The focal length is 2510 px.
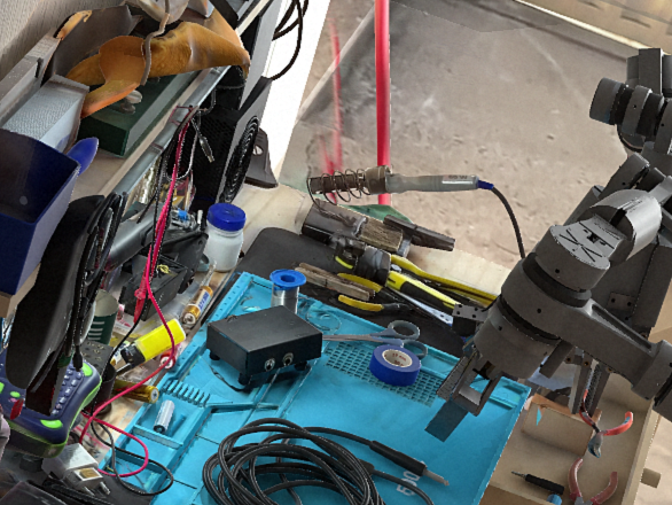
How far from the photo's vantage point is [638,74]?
290.4 cm

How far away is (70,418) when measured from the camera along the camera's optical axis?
2.383 meters

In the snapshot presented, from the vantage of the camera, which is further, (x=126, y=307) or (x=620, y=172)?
(x=126, y=307)

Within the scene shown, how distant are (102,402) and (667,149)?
0.642 metres

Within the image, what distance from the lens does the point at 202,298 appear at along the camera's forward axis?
2.726 meters

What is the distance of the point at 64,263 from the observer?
2.138 meters

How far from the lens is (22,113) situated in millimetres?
2242

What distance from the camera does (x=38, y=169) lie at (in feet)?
7.119

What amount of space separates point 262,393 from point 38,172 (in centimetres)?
54.6

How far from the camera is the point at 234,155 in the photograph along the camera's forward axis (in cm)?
290.6

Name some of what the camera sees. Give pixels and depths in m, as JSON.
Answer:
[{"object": "black audio cable", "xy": [333, 467], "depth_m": 2.526}, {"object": "orange cloth", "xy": [109, 55], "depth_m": 2.352}, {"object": "solder spool", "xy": [284, 279], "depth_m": 2.765}]

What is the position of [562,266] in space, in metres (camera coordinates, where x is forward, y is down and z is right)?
(2.120, 0.012, 0.191)

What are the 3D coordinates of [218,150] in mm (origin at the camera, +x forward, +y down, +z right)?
(2879, -116, -135)

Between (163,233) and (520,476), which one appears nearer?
(163,233)

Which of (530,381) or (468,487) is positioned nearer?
(468,487)

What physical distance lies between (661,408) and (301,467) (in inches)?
19.53

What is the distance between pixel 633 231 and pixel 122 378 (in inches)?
24.42

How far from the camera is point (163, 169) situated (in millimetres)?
2454
